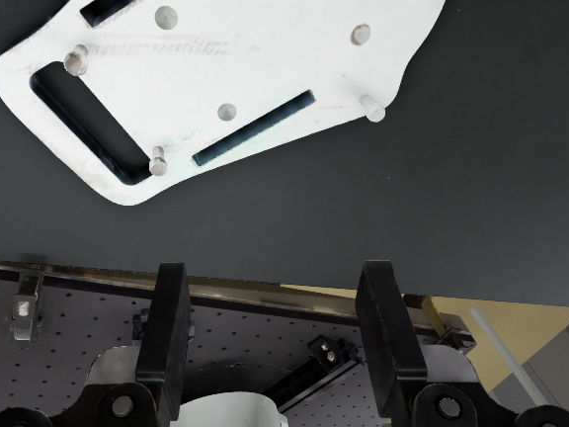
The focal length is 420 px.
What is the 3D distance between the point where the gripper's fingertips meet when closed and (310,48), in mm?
188

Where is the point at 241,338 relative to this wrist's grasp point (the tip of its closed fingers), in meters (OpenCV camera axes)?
(-0.047, 0.124, 0.357)

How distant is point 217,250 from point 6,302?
0.196 metres

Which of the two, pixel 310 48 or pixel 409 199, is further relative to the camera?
pixel 409 199

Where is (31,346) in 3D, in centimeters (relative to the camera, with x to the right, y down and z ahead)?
(-25.6, 13.4, 41.4)

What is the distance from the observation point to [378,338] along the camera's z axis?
0.109 metres

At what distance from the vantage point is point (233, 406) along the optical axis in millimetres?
472

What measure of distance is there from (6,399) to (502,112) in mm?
585

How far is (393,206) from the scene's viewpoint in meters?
0.412

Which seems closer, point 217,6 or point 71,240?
point 217,6

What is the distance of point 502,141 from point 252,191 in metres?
0.228

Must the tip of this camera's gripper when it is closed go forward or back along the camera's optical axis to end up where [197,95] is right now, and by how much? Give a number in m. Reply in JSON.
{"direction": "forward", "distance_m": 0.140}

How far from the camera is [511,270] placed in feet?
1.752

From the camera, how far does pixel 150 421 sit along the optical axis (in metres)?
0.081

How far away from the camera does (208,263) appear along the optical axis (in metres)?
0.401

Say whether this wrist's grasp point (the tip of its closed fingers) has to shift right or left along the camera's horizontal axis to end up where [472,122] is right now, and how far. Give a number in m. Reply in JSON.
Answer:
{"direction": "right", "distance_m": 0.161}

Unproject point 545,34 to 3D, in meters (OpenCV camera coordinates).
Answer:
(0.195, -0.135, 0.332)

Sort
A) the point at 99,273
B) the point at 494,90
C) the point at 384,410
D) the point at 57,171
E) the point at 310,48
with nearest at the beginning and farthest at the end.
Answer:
the point at 384,410, the point at 310,48, the point at 57,171, the point at 494,90, the point at 99,273

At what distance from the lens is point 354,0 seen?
25.9 centimetres

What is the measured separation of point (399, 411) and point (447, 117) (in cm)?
31.0

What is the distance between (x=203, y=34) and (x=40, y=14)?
95 millimetres

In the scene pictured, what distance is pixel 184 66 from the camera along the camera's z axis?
25.8cm

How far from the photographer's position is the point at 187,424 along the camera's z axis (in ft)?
1.513

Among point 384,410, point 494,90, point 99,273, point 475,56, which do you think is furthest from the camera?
point 99,273

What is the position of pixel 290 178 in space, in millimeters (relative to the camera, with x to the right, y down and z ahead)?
(5, -30, 360)

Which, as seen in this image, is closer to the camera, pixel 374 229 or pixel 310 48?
pixel 310 48

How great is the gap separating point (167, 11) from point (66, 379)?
1.360 feet
